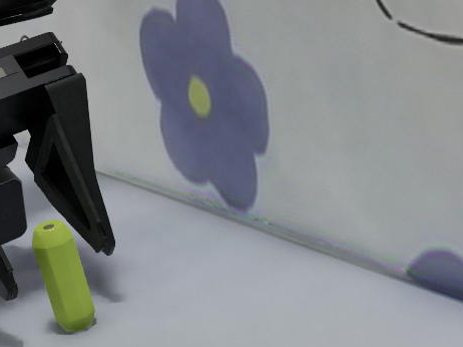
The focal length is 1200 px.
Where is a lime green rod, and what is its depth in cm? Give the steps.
Pixel: (79, 312)
Edges: (47, 221), (79, 330)
Size in pixels = √((79 − 47)² + (330 − 221)²) = 114 px
True size ≈ 5.3 cm
Distance from the camera = focal length × true size / size in pixels = 1200 × 5.3 / 114 = 55.8 cm
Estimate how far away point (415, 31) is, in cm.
48.1
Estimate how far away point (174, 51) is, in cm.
63.8
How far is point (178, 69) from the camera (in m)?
0.642
